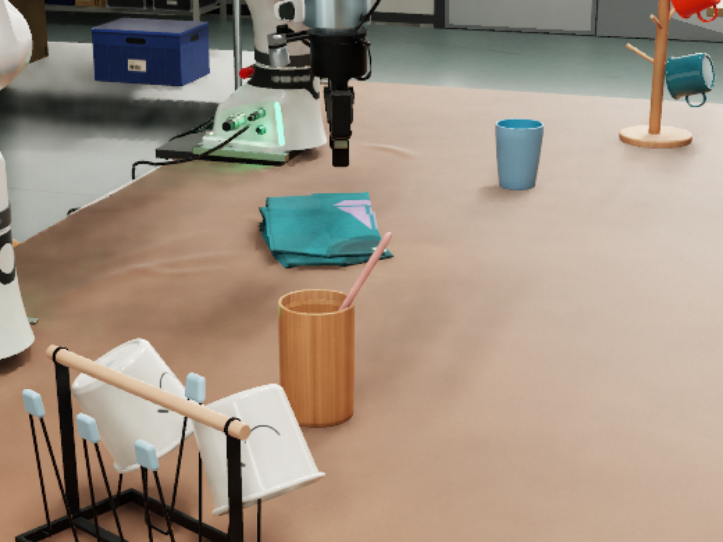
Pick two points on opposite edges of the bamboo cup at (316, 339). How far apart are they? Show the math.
True span ≈ 14.9 cm
Endpoints: (316, 289), (316, 428)
Apparent span = 428 - 289 = 139 px
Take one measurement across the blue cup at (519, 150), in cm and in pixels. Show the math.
True span ≈ 12.5 cm
Endpoints: (519, 118), (519, 190)
Apparent span = 190 - 118 = 72 px
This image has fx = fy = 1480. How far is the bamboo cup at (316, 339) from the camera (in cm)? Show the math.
Depth = focal length · true span / apparent span = 1480 · 14.9 / 139 = 158.6 cm
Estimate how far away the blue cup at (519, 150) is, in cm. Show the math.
Depth = focal length · true span / apparent span = 1480 · 12.5 / 72 = 256.9 cm
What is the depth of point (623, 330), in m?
1.825
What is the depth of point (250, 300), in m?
1.923
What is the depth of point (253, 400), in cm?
120.1
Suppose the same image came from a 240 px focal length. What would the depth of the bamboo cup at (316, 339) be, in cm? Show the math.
Depth = focal length · true span / apparent span = 240 · 14.9 / 139 = 25.7 cm
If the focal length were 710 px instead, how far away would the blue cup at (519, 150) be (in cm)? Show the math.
Depth = focal length · true span / apparent span = 710 · 12.5 / 72 = 123.3 cm
